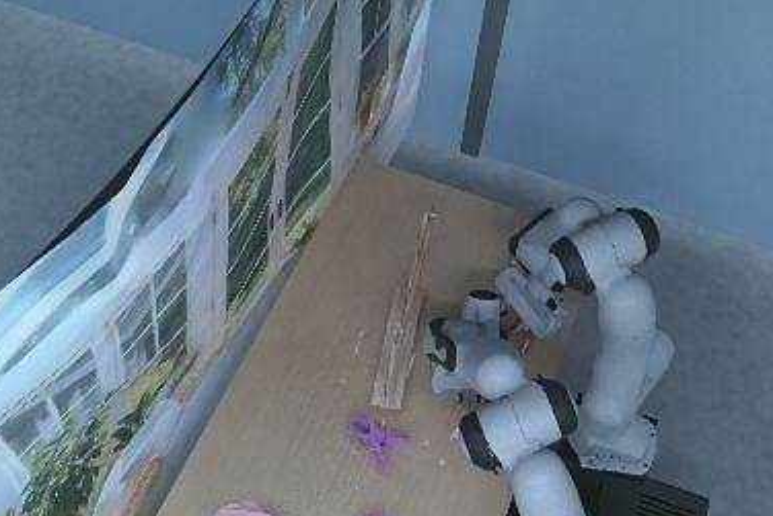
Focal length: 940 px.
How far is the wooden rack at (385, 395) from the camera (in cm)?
230.8
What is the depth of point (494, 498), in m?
2.167
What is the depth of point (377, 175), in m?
2.610
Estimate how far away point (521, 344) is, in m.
2.381
